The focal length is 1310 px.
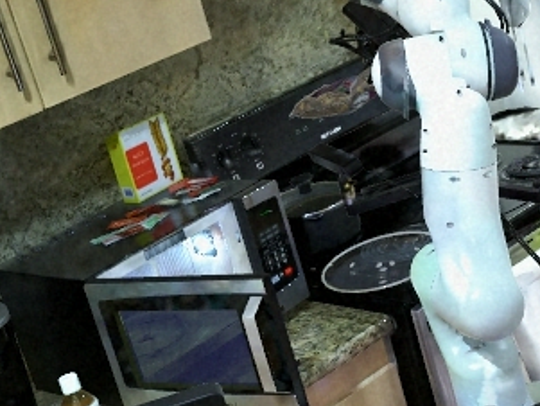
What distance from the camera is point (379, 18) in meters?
2.369

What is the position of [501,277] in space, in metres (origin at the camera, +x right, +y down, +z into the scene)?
(0.326, 0.105, 1.824)

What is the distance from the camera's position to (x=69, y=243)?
258.4 cm

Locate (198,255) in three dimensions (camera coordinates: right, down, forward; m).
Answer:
(-0.145, 0.108, 2.673)

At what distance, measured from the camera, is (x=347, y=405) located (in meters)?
2.533

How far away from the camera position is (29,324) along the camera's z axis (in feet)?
8.353

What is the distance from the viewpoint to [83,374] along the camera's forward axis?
2.482 metres

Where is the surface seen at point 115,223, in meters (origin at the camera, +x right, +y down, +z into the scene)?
(-0.305, 0.041, 2.617)

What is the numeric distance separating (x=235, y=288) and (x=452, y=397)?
65.6 cm

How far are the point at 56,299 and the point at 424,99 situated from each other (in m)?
0.895

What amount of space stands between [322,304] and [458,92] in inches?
37.10

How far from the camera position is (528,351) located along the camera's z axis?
2.614 m

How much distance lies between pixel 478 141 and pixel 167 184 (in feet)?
3.537

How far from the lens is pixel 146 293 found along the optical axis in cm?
225.8

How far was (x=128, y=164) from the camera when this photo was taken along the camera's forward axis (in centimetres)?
269.9

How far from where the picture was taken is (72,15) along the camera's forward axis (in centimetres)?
241.2

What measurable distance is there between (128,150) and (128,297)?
498mm
